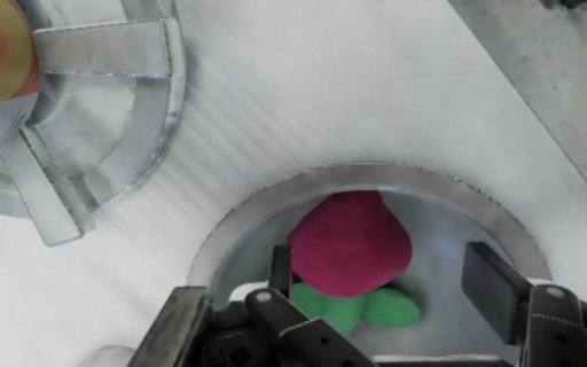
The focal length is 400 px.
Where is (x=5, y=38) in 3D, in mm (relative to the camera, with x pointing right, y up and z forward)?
(-80, 40, 111)

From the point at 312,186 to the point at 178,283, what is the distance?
0.08 metres

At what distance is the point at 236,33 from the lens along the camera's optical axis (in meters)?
0.14

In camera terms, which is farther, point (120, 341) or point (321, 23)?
point (120, 341)

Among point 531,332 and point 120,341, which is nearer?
point 531,332

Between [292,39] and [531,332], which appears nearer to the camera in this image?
[531,332]

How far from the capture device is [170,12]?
133 mm

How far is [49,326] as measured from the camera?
0.20m

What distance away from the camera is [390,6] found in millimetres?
133

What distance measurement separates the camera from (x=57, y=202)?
0.14 meters

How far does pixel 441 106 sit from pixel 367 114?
0.087 ft

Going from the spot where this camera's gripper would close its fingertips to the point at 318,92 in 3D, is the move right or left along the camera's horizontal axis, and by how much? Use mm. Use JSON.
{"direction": "left", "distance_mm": 24}

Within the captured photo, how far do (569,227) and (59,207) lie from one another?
0.632 ft

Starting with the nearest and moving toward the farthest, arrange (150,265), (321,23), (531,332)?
1. (531,332)
2. (321,23)
3. (150,265)

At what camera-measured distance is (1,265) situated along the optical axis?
186 millimetres

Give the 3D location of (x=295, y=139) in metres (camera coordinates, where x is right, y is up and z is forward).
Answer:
(0.001, 0.017, 0.152)

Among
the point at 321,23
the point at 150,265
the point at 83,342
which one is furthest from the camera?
the point at 83,342

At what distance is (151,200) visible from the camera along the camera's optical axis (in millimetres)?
167

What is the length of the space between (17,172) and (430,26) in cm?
15.1

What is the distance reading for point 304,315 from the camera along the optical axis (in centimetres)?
10.5

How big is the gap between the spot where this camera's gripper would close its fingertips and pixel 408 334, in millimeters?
95

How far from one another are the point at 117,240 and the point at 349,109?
11.5 cm

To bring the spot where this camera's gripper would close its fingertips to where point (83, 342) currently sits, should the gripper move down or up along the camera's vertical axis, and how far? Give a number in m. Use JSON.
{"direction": "down", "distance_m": 0.049}

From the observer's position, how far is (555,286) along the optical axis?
0.385 feet

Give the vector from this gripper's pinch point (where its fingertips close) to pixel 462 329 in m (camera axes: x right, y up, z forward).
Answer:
(0.058, -0.048, 0.046)

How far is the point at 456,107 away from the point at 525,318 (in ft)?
0.24

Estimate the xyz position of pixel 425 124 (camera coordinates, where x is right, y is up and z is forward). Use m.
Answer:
(0.049, 0.022, 0.146)
